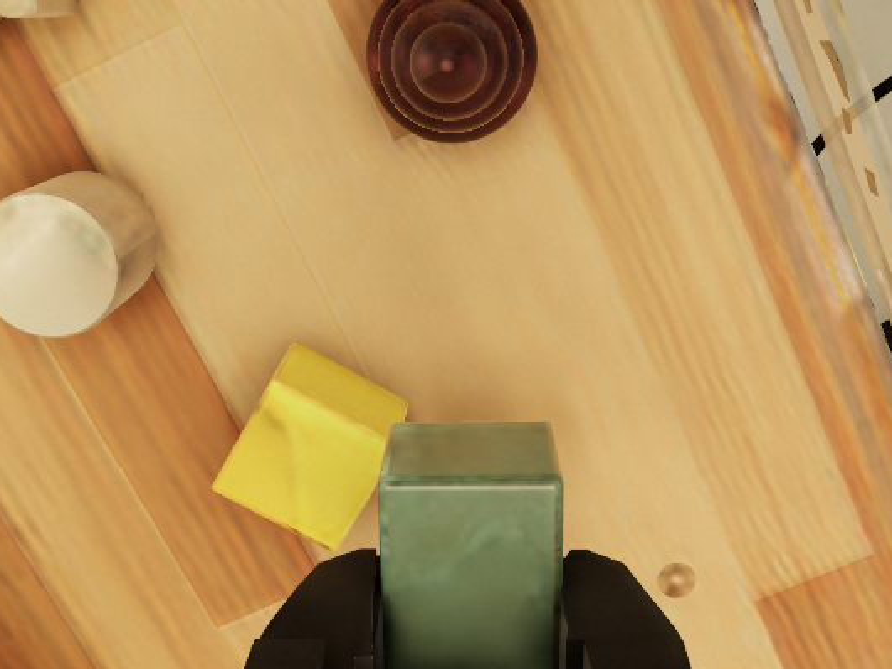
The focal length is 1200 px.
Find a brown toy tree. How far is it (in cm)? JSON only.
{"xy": [457, 79], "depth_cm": 20.2}
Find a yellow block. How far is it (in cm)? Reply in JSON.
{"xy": [304, 471], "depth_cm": 24.6}
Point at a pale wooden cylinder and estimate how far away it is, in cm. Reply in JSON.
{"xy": [91, 263], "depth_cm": 23.1}
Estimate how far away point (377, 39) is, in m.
0.235
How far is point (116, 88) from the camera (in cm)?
25.0
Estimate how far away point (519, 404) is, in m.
0.272
